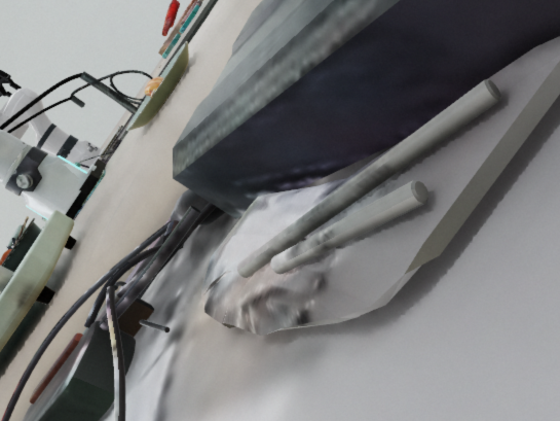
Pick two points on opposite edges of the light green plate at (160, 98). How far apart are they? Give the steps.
Actual size ~ 16.5 cm
Edge pixels: (137, 127), (188, 50)
Size in pixels = sqrt((188 - 137)**2 + (127 - 50)**2) = 92 px
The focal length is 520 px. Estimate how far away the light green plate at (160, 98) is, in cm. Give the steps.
Depth = focal length * actual size / size in pixels = 520 * 16.5 / 92 = 93.3 cm
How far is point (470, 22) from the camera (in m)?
0.122
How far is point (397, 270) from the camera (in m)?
0.119
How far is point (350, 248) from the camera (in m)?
0.135
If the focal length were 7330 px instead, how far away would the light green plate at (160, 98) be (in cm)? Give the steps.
Depth = focal length * actual size / size in pixels = 7330 * 16.5 / 92 = 1314.6 cm
